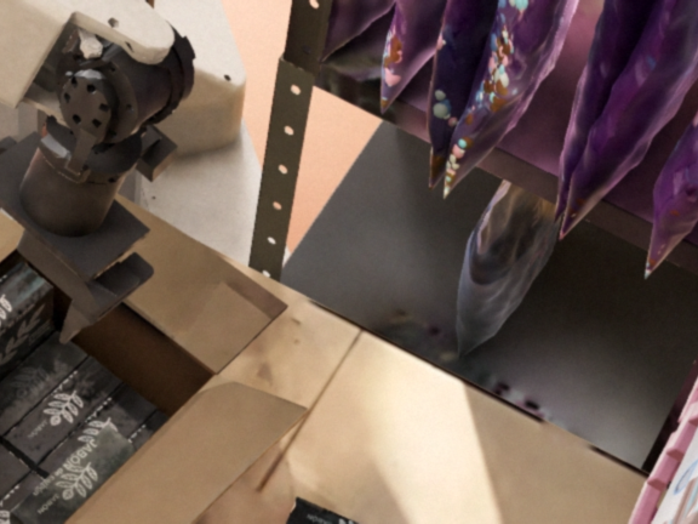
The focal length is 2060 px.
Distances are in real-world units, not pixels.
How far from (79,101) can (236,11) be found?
1.90 meters

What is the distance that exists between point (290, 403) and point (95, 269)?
245 millimetres

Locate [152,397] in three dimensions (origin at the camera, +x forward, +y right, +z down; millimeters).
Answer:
(1638, -157, 107)

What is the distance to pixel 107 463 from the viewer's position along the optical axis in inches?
59.21

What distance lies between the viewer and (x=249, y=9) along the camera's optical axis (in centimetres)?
309.7

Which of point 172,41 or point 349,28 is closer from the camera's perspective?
point 172,41

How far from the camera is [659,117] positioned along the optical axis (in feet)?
4.63

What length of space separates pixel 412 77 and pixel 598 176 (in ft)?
0.59

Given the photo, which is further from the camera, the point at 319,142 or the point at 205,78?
the point at 319,142

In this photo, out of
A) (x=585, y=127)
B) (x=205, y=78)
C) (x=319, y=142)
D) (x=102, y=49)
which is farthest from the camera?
(x=319, y=142)

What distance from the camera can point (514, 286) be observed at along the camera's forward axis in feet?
5.76

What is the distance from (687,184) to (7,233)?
53.5 cm

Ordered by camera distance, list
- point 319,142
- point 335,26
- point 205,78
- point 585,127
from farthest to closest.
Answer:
point 319,142
point 205,78
point 335,26
point 585,127

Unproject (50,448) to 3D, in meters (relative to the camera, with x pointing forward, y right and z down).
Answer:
(1.578, -0.229, 0.143)

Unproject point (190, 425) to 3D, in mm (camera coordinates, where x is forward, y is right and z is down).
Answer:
(1503, -115, 119)

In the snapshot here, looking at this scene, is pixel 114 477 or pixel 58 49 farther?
pixel 114 477

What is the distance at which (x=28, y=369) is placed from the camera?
1.61 metres

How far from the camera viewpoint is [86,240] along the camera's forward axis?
1.31 meters

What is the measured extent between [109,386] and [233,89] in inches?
38.49

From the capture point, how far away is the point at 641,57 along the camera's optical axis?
52.73 inches

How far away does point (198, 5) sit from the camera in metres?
2.59

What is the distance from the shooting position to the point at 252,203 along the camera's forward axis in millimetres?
2590

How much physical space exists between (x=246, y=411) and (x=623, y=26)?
1.303 feet
